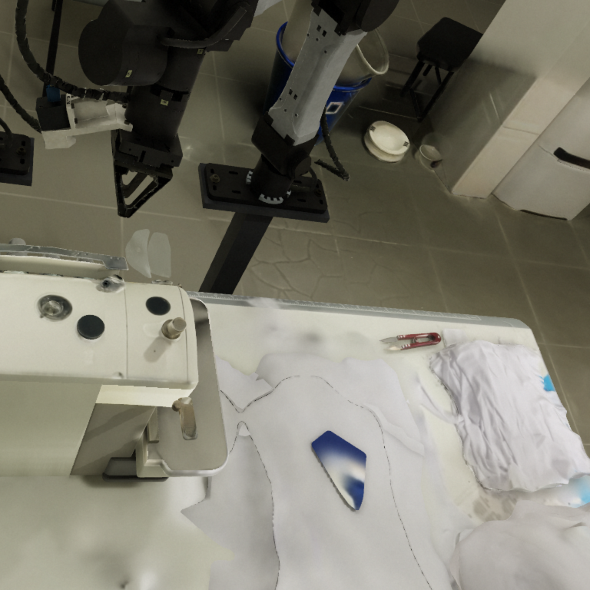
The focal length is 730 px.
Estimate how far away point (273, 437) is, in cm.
90.9
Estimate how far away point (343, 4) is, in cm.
85.4
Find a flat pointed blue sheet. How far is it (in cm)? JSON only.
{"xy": [351, 466], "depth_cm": 91.7}
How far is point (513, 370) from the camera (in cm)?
109.1
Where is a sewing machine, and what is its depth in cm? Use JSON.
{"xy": [112, 361], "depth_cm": 64.7}
